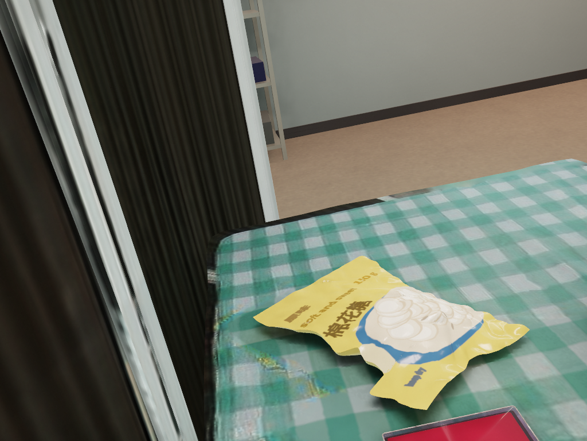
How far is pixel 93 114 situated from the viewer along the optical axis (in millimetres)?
814

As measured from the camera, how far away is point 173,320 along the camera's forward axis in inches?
40.32

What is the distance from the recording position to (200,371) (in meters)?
1.12

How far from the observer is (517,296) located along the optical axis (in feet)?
2.08

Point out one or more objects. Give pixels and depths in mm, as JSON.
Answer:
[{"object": "yellow marshmallow bag", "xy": [386, 309], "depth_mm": 572}]

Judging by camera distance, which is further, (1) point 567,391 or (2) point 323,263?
(2) point 323,263

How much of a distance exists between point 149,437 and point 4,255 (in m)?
0.20

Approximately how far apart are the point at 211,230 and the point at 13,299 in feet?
2.70

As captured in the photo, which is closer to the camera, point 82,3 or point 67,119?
point 67,119

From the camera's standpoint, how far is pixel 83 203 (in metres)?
0.32

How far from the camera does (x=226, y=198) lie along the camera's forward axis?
45.59 inches

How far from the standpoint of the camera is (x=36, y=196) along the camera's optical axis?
30.0cm

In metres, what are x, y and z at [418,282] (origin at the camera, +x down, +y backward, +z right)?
(0.083, -0.694, 0.168)

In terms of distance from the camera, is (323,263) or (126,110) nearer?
(323,263)

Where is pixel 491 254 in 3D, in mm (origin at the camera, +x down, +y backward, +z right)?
(48, -729, 281)

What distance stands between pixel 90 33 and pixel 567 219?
787 mm

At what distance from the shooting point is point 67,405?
329 mm

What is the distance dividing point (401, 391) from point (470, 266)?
0.913ft
